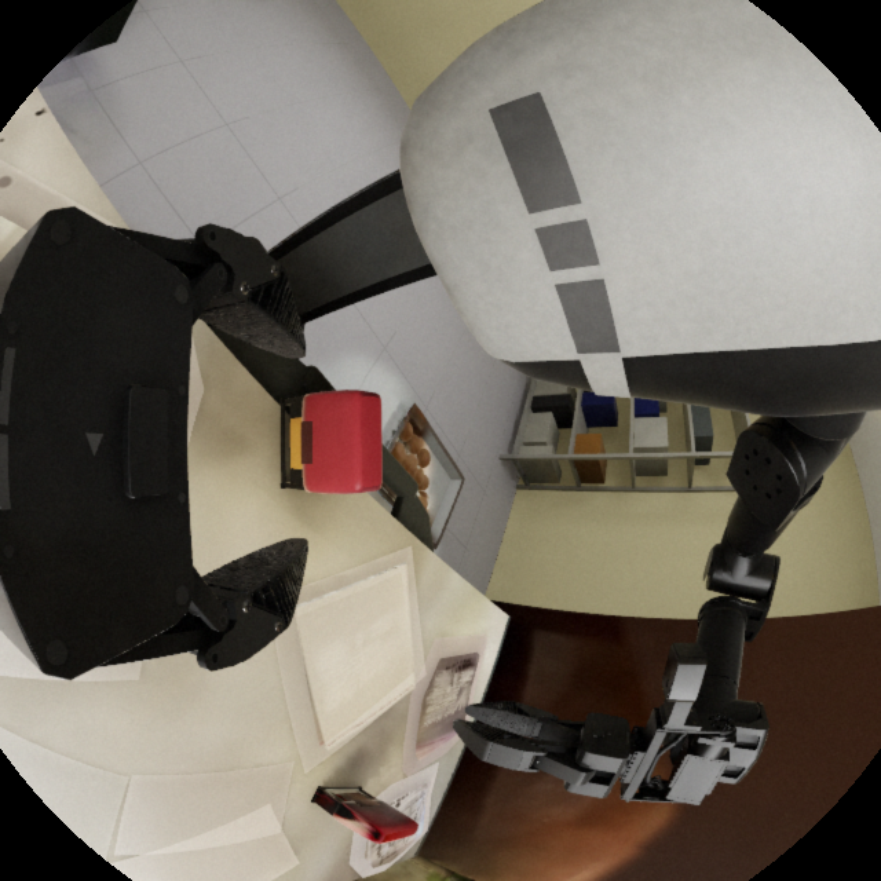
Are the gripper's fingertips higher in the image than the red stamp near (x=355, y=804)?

Yes.

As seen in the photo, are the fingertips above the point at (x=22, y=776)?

Yes.

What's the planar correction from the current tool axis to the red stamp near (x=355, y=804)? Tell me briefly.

It's 19 mm to the left and 366 mm down.

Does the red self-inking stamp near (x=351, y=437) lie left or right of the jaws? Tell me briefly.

Should be right.

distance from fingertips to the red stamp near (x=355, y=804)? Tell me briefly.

Distance is 370 mm.

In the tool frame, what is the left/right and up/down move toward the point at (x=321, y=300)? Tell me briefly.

Move 149 mm to the left and 235 mm up.

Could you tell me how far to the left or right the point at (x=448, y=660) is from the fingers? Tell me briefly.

Approximately 57 mm to the right.

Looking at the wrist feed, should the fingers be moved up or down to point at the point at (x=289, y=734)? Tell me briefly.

Down in the wrist-cam view.

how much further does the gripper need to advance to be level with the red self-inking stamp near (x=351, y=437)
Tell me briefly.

29 mm from the fingertips.

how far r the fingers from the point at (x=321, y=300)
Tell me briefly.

428 mm, roughly.

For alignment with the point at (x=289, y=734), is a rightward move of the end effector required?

No

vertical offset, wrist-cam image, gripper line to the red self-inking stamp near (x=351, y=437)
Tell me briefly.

That's 7 mm up, gripper frame.

